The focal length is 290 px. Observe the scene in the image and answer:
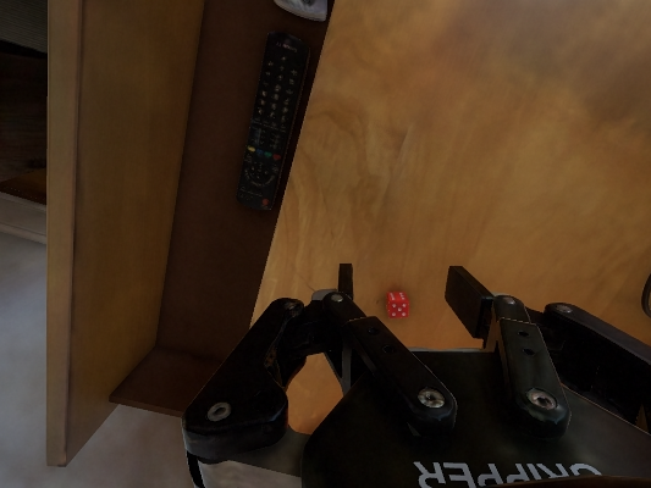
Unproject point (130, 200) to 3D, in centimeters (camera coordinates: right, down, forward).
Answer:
(-21.3, -4.7, 32.6)

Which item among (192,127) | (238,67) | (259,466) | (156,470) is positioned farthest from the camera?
(156,470)

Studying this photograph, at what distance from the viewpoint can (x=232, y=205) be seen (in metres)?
0.425

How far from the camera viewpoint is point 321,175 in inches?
7.60

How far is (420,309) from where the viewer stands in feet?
0.728

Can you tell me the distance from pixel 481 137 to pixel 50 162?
12.96 inches

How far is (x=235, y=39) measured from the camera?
36.0 cm

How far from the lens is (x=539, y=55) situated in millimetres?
165

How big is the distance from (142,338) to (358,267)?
40.8cm

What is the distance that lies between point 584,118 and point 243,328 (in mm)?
492

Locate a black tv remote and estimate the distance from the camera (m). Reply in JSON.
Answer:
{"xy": [270, 109], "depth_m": 0.359}

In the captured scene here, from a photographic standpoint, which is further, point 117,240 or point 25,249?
point 25,249

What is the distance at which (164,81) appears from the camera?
1.055 ft

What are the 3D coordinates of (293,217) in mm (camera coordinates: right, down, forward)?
(-22, -18, 203)

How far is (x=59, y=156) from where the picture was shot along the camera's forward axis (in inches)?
9.55

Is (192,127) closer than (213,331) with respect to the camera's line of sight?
Yes

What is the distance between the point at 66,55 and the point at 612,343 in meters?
0.354

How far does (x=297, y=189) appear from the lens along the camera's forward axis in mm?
197
